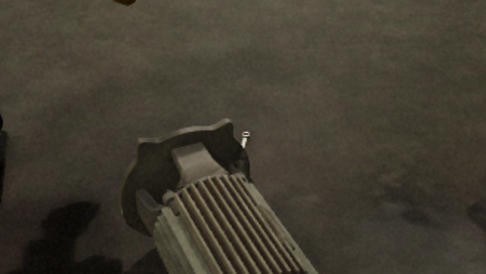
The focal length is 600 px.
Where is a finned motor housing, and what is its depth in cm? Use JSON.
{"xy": [173, 174], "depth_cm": 85.2}
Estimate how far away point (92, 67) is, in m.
1.324
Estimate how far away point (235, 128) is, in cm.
118.1
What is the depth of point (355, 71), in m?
1.381
